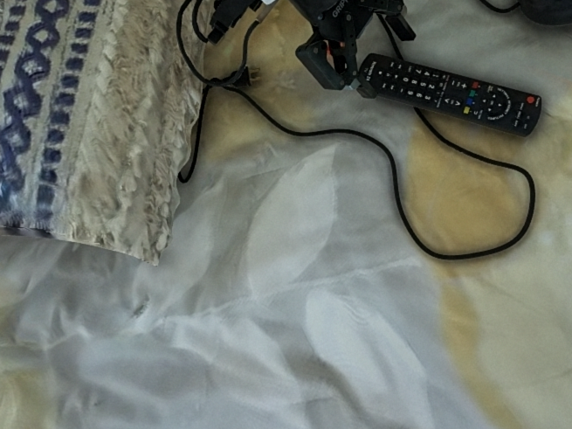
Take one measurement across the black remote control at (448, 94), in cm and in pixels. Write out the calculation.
Actual size ≈ 5.2 cm
Opposite edges: (443, 114), (454, 73)
Size in the image = √((454 − 443)² + (114 − 73)²) = 42 px
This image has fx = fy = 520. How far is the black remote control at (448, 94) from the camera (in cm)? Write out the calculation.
Distance = focal length × actual size / size in the image = 520 × 5.2 / 42 = 64.4 cm
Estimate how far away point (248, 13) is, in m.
0.71
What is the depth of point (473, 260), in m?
0.58
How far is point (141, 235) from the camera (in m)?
0.57
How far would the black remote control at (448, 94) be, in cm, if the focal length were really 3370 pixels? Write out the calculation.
Distance = focal length × actual size / size in the image = 3370 × 5.2 / 42 = 417.2 cm
